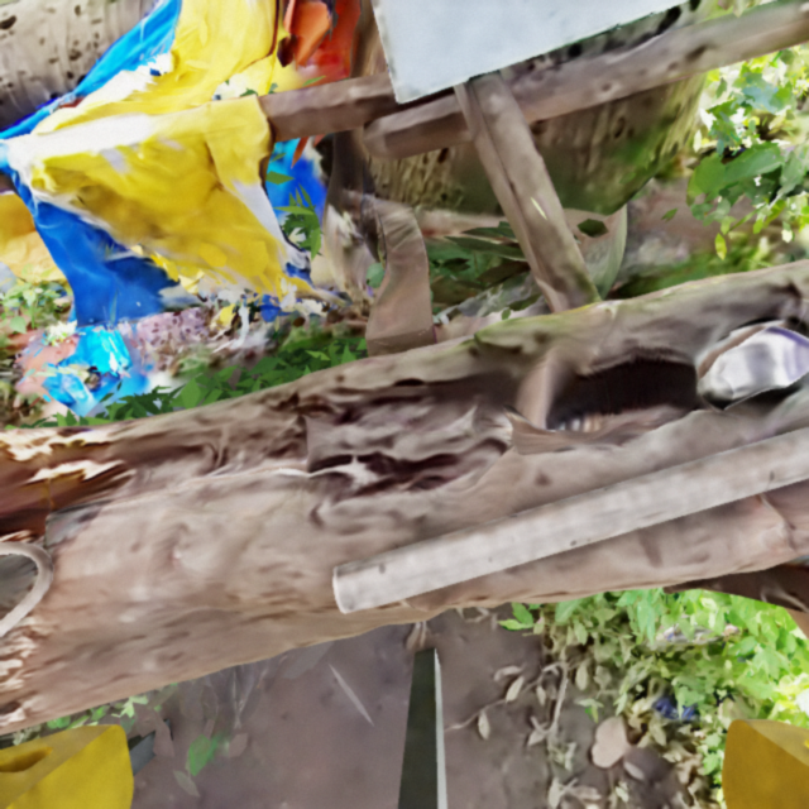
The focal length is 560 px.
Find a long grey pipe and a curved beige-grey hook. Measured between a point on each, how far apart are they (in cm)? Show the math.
Long grey pipe: pixel (506, 536), depth ≈ 31.0 cm
Curved beige-grey hook: pixel (42, 563), depth ≈ 34.9 cm
Gap in the image plane ≈ 28.1 cm
Depth gap = 34.9 - 31.0 = 3.9 cm
Total distance = √(gap in the image plane² + depth gap²) = √(28.1² + 3.9²) = 28.4 cm
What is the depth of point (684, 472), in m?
0.315
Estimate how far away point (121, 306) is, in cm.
89.0
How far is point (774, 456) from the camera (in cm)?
31.1
